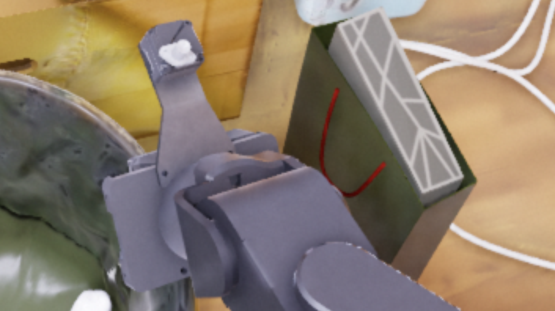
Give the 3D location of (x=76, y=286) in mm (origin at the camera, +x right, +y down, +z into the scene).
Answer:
(-145, 95, 972)

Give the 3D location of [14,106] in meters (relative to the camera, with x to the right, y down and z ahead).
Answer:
(-0.160, -0.030, 0.829)

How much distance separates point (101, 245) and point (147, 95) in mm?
215

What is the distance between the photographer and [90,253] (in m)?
0.943

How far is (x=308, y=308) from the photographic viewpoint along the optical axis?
1.995 ft

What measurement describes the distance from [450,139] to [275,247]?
0.348 m

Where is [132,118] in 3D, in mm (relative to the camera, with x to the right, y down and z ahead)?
(-120, -31, 1127)

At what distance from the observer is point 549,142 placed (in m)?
1.212

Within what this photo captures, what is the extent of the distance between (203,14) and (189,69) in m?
0.293

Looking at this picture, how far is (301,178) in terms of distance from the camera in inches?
26.33

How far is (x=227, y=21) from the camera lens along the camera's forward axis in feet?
3.377

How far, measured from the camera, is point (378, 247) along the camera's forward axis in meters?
1.030

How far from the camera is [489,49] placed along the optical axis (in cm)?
124.9

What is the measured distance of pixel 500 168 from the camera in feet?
3.917

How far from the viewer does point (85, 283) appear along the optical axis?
0.970m
